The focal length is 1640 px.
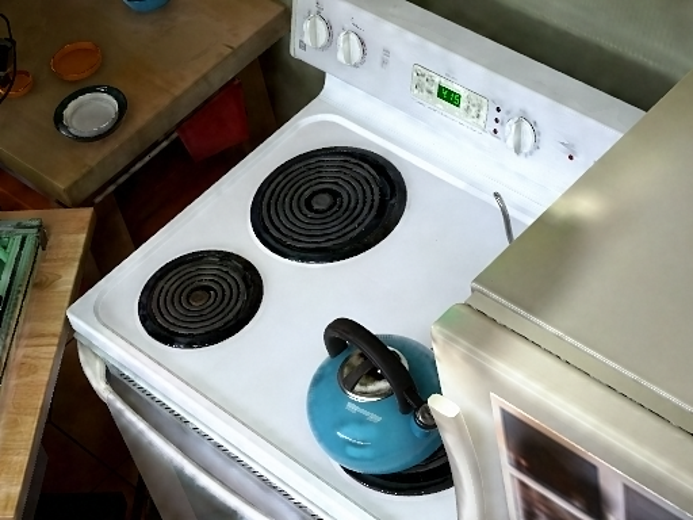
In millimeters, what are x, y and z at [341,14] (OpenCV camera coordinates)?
(-7, -374, 2500)

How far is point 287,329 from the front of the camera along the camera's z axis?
2396 millimetres

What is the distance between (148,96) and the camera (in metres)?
2.787

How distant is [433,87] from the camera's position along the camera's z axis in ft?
7.930

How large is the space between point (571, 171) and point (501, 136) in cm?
12.8

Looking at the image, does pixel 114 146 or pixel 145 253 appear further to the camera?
pixel 114 146

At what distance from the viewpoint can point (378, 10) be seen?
2460 millimetres

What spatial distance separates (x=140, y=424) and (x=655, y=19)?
937 mm

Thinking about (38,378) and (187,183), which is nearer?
(38,378)

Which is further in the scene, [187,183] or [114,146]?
[187,183]

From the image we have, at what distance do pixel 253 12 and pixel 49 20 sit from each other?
38.5 cm

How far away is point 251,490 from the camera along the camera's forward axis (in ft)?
7.867

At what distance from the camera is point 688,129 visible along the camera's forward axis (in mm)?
1444

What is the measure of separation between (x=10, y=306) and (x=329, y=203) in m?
0.514

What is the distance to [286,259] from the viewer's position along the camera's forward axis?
2489mm

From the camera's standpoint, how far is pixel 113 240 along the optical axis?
293.6 centimetres

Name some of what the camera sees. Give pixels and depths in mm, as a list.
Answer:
- stove knob (349, 53): 2500 mm
- blue kettle (368, 448): 2129 mm
- orange round container (85, 64): 2868 mm

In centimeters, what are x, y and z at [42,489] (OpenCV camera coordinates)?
(-62.7, 47.3, 338.7)
